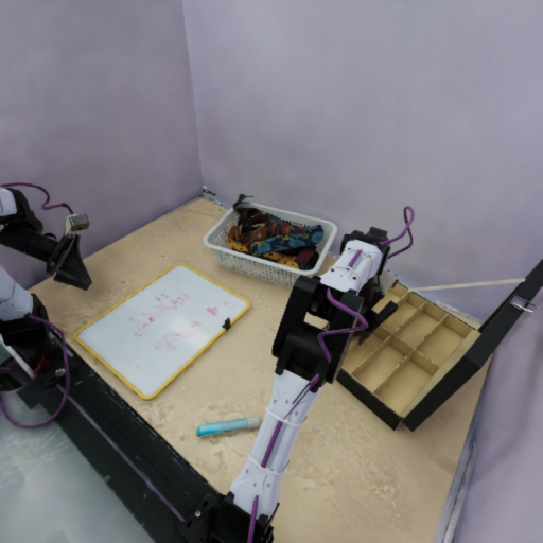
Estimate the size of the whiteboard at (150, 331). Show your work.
Actual size ≈ 35.8 cm
Opposite edges: (109, 371), (208, 277)
Apparent size = sqrt((208 - 109)^2 + (371 - 277)^2) = 137 px
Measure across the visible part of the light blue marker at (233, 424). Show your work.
Actual size ≈ 12.5 cm
Opposite edges: (196, 431), (259, 420)
Apparent size = sqrt((259 - 196)^2 + (431 - 420)^2) = 64 px
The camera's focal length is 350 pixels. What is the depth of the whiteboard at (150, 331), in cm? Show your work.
Depth = focal length * actual size / apparent size = 350 * 35.8 / 137 = 91.5 cm
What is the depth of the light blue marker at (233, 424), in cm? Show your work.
Depth = focal length * actual size / apparent size = 350 * 12.5 / 64 = 68.4 cm
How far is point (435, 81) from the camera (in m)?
0.734
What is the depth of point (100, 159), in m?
1.011
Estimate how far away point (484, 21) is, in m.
0.640
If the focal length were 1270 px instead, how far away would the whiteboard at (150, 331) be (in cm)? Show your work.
Depth = focal length * actual size / apparent size = 1270 * 35.8 / 137 = 331.9 cm
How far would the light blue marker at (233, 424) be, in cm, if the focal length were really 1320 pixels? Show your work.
Depth = focal length * actual size / apparent size = 1320 * 12.5 / 64 = 257.8 cm
